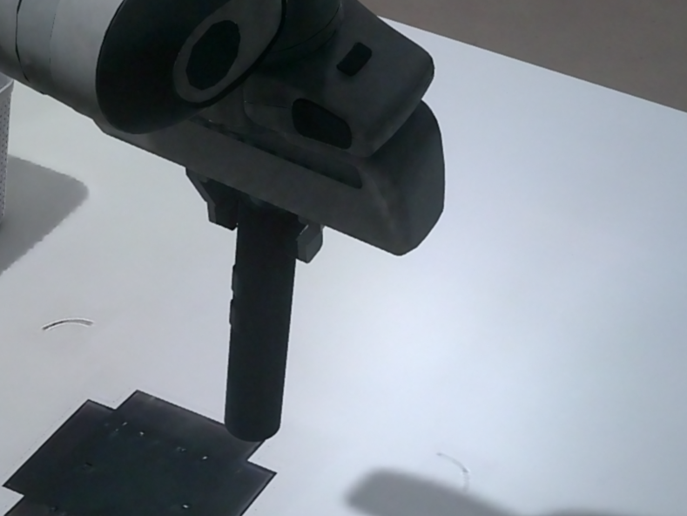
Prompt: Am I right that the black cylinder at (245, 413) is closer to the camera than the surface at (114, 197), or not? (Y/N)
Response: Y

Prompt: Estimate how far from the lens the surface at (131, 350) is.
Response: The z-distance from the camera to the surface at (131, 350) is 1.32 m.

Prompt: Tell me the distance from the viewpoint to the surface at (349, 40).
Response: The surface at (349, 40) lies at roughly 0.88 m from the camera.

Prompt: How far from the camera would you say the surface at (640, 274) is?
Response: The distance from the camera to the surface at (640, 274) is 1.44 m.

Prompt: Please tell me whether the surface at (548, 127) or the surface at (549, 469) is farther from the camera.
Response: Of the surface at (548, 127) and the surface at (549, 469), the camera is farther from the surface at (548, 127).

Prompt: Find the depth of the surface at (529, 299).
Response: The depth of the surface at (529, 299) is 1.41 m.

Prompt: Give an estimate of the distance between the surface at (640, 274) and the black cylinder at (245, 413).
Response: A straight line from the surface at (640, 274) to the black cylinder at (245, 413) would be 0.47 m long.

